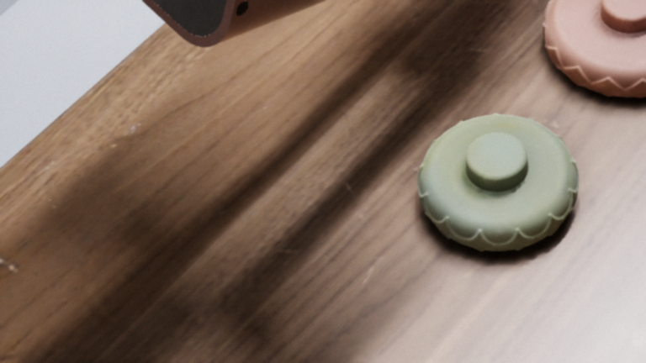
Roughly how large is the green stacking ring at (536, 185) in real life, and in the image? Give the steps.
Real size: about 6.5 cm
Edge pixels: (417, 182), (578, 182)
Size in pixels = 578 - 417 = 161 px
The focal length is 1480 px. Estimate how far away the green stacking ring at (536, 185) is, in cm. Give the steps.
Distance = focal length * real size / size in pixels = 1480 * 6.5 / 161 = 59.8 cm
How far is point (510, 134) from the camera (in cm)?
61.4
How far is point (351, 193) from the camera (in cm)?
62.7
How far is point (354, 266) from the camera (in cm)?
60.4
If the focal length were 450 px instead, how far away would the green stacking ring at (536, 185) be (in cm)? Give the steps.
Distance = focal length * real size / size in pixels = 450 * 6.5 / 161 = 18.2 cm
